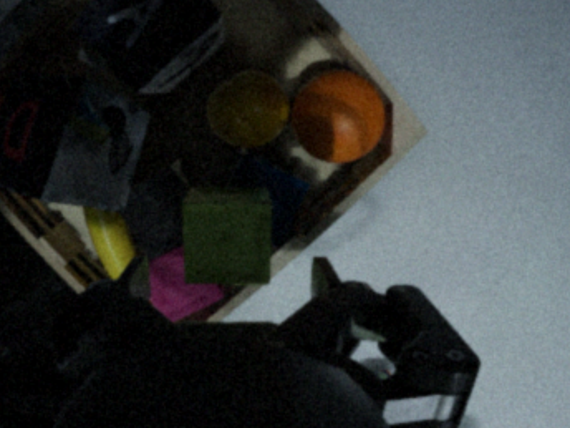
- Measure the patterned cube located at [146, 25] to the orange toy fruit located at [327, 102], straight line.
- approx. 13.4cm
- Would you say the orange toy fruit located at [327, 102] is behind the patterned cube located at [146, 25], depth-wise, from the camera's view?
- yes
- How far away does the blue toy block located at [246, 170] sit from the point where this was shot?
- approx. 28.8cm
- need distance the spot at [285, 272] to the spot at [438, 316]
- approx. 25.2cm
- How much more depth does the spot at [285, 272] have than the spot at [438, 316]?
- approx. 24.7cm
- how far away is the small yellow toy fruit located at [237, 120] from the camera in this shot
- approx. 27.5cm
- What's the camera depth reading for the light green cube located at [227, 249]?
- approx. 24.7cm
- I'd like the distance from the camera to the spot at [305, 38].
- approx. 31.6cm
